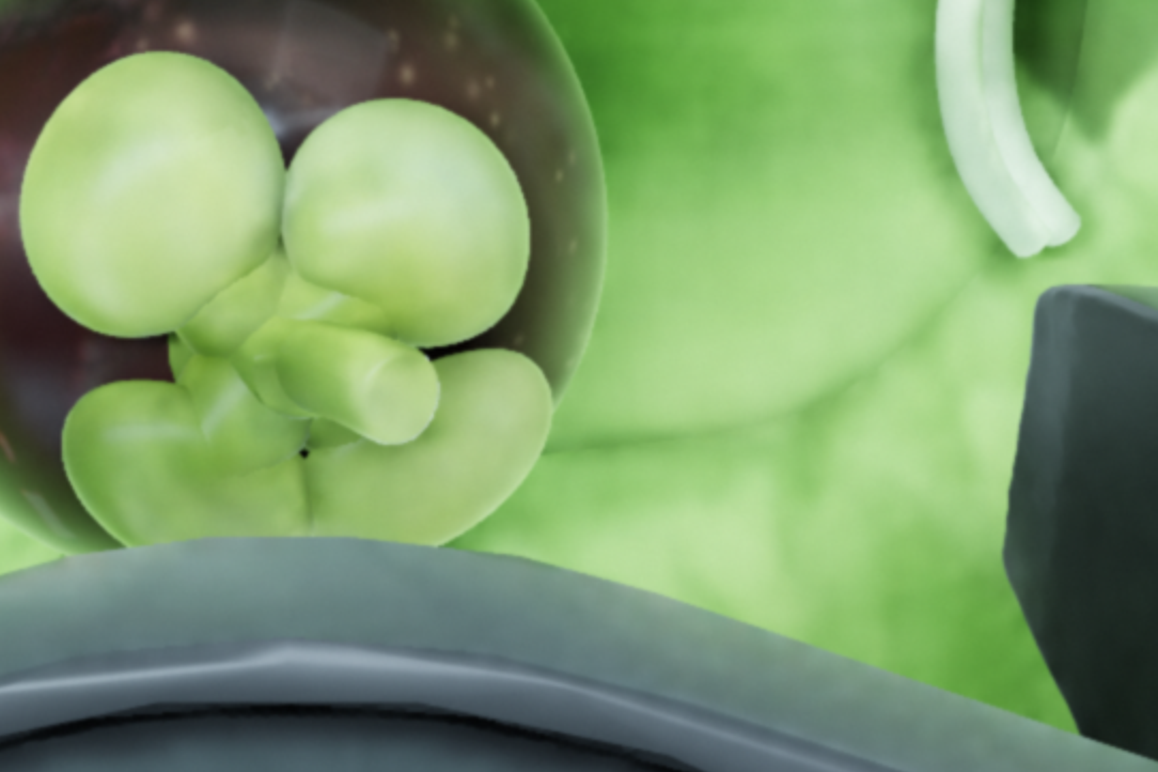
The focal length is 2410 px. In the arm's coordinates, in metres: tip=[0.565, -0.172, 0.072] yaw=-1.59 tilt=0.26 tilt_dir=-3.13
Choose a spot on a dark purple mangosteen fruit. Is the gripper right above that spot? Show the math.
Dark purple mangosteen fruit: pixel (171, 63)
Where the gripper would land: (315, 285)
Offset right in the picture ≈ -0.010 m
Offset up in the picture ≈ 0.015 m
Picture right, in the arm's axes = (cos(yaw), sin(yaw)) = (cos(-1.59), sin(-1.59)) = (-0.019, -1.000)
Picture up, in the arm's axes = (-sin(yaw), cos(yaw)) = (1.000, -0.019)
Move = offset right × picture right + offset up × picture up = -0.010 × (-0.019, -1.000) + 0.015 × (1.000, -0.019) = (0.015, 0.010) m
New position = tip + move = (0.565, -0.172) + (0.015, 0.010) = (0.580, -0.162) m
Length of the move = √(0.015² + 0.010²) = 0.018 m
Lined up (within 0.02 m)? 0.018 < 0.02, so yes
